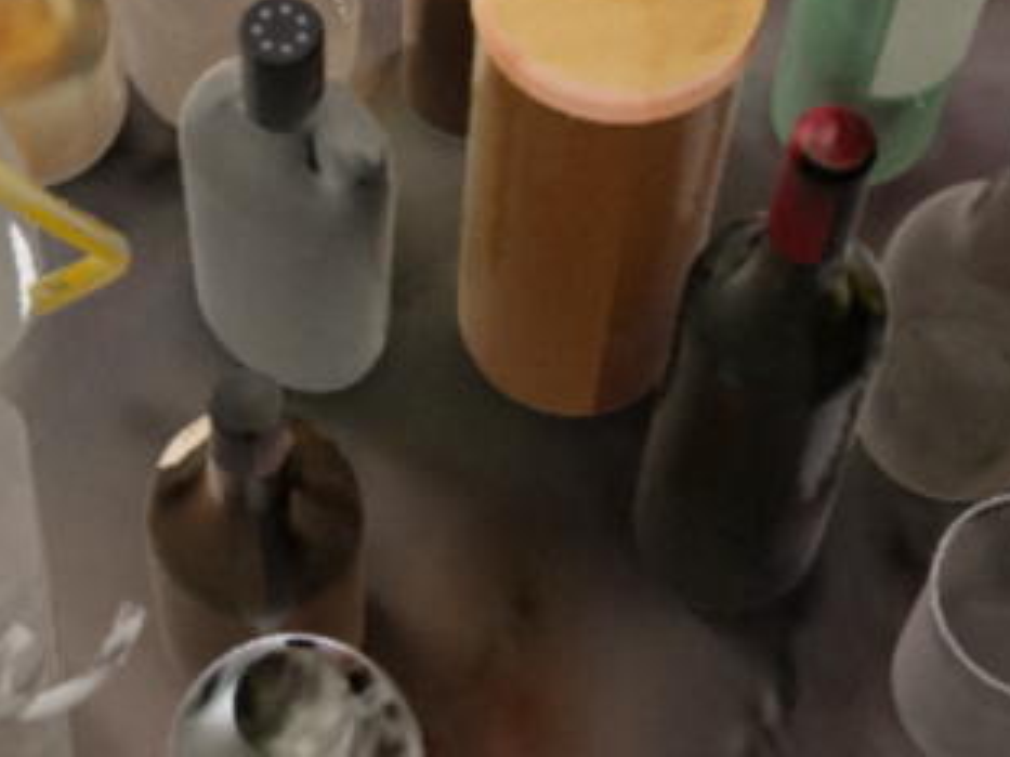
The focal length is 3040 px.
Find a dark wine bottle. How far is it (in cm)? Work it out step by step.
Location: (725, 384)
Endpoints: (659, 387), (853, 444)
Size in pixels = √((853 - 659)² + (444 - 387)²) = 202 px
Real size ≈ 7.1 cm
Depth = focal length × real size / size in pixels = 3040 × 7.1 / 202 = 106.9 cm
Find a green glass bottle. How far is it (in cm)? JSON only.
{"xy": [881, 24], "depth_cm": 117.6}
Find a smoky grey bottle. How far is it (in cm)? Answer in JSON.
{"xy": [306, 274], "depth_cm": 115.9}
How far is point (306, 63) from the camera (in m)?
1.071
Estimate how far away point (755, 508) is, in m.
1.104
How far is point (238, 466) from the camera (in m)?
1.034
